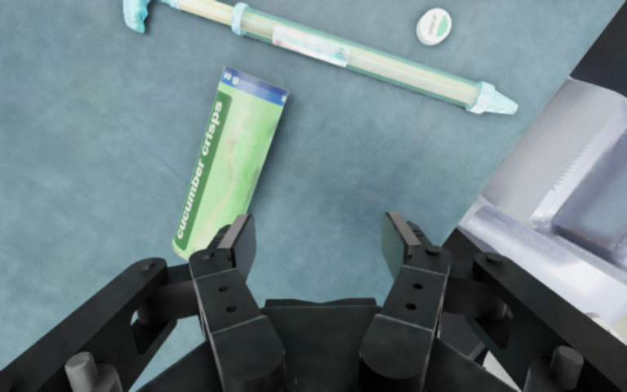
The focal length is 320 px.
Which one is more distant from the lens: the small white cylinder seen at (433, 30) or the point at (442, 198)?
The point at (442, 198) is the farther one.
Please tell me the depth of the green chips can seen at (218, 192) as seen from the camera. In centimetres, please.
Around 31.6 cm.
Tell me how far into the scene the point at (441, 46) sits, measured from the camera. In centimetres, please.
Estimated at 33.3 cm.
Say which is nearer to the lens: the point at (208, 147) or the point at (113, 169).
The point at (208, 147).
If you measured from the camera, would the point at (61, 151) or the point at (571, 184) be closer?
Looks like the point at (61, 151).
